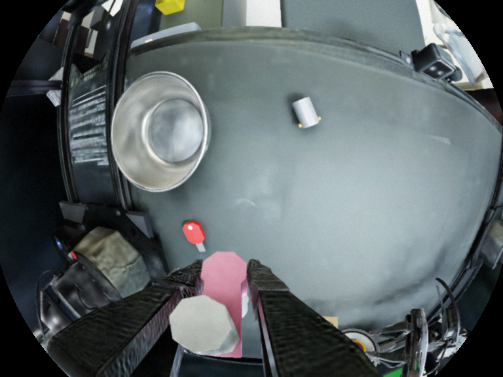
lateral correction for the key = left: 0.06 m
gripper lateral delta to the metal bowl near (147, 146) = left: 0.12 m
offset to the silver cylinder, gripper frame = right: 0.06 m, then up: 0.08 m, then forward: 0.11 m
EE-frame vertical error the metal bowl = up: 0.04 m
forward end effector travel left to the key = 0.12 m
the metal bowl forward offset from fingertips along the approach axis = 0.14 m
